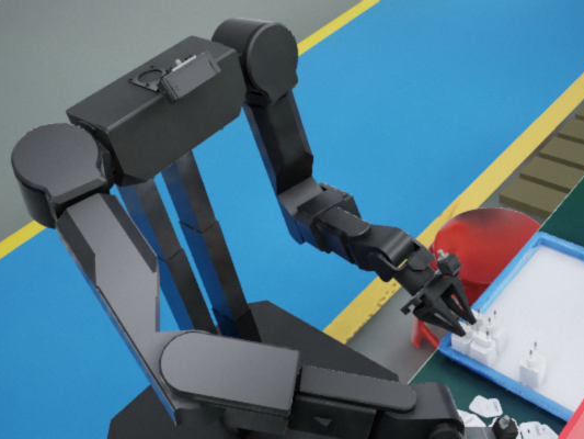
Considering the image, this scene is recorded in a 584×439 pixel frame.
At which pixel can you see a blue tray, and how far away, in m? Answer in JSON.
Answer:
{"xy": [574, 250], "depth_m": 1.274}

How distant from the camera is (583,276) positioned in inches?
49.19

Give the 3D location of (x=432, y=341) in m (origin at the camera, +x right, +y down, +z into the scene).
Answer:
(0.412, 0.359, 2.030)

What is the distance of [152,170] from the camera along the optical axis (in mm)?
1077

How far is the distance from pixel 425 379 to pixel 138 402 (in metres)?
0.986

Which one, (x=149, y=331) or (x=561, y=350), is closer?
(x=149, y=331)

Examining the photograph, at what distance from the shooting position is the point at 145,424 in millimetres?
1820

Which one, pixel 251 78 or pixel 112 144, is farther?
pixel 251 78

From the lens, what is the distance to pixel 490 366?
114.0 cm

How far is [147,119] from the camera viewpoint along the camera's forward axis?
103.7 centimetres

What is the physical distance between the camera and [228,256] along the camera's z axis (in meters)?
1.461

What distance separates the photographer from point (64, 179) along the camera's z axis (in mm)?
957

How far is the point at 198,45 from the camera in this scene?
45.10 inches

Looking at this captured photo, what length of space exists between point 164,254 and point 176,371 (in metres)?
0.527

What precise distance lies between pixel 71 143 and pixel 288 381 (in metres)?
0.459

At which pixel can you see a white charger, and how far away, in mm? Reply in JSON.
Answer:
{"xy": [480, 342], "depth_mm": 1119}

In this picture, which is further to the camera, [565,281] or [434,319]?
[565,281]

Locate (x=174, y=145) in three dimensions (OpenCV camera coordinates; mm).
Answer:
(-183, -116, 1091)

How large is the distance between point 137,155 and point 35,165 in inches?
5.82
